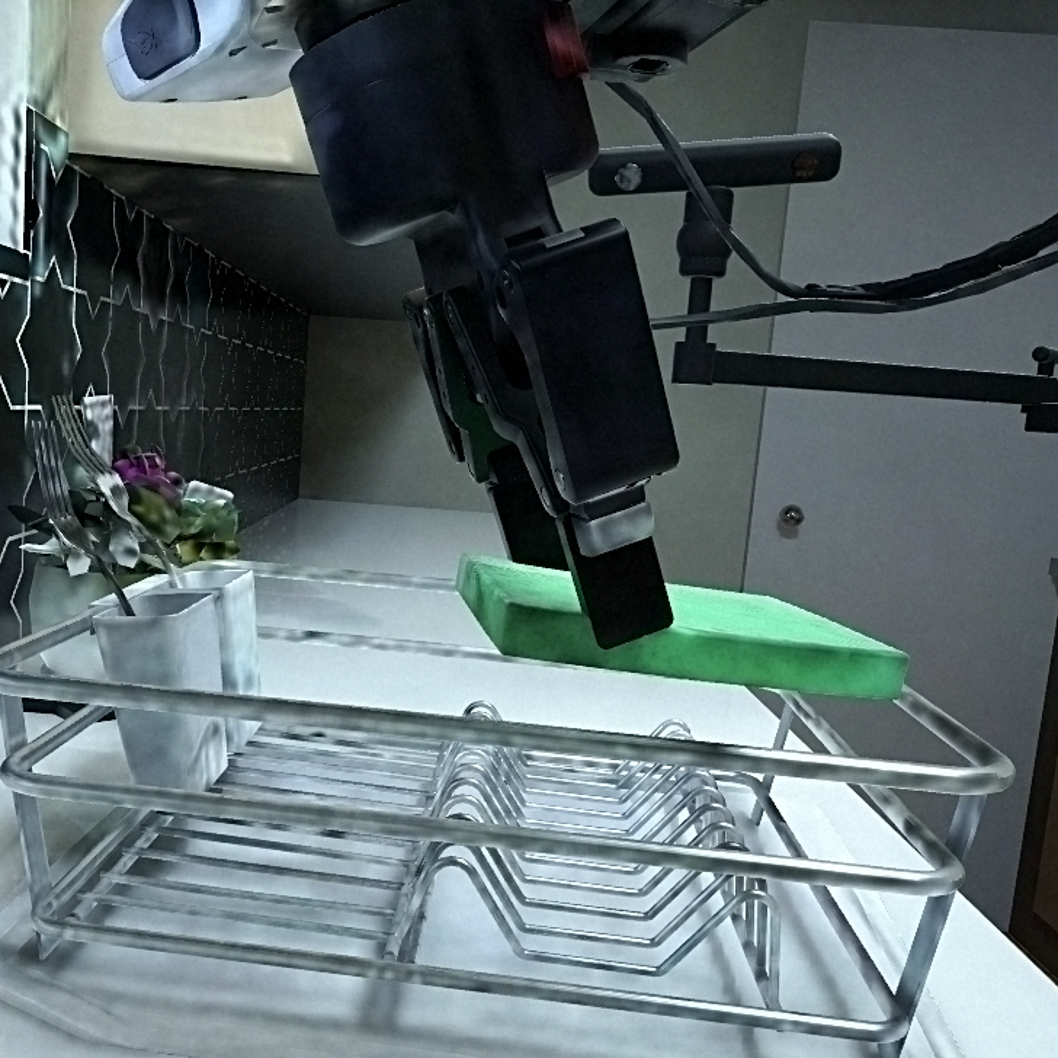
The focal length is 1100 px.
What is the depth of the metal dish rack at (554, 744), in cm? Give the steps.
Physical size ≈ 35.7 cm
Opposite edges: (6, 760), (961, 885)
Apparent size = √((961 - 6)² + (885 - 760)²) = 963 px
Distance = focal length × physical size / apparent size = 1100 × 35.7 / 963 = 40.8 cm
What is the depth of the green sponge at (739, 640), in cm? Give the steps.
Physical size ≈ 12.4 cm
Opposite edges: (463, 601), (908, 665)
Apparent size = √((908 - 463)² + (665 - 601)²) = 450 px
Distance = focal length × physical size / apparent size = 1100 × 12.4 / 450 = 30.3 cm
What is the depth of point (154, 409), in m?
1.298
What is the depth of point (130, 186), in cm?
106.8
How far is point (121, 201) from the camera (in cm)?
111.4
